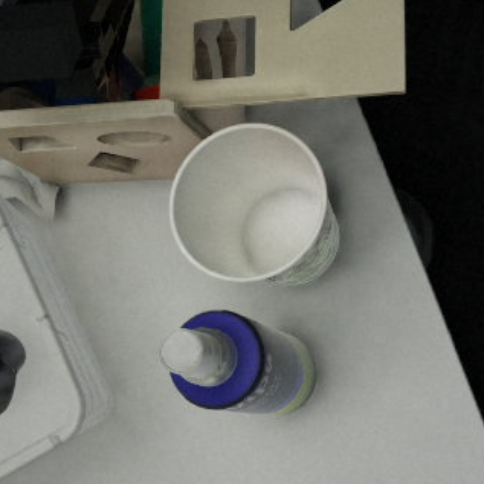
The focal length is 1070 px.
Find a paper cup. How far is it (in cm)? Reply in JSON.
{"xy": [229, 196], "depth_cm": 65.4}
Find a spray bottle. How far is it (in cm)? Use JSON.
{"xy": [255, 377], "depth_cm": 53.5}
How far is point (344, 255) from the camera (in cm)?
66.9
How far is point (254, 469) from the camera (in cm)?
66.1
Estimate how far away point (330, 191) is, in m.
0.680
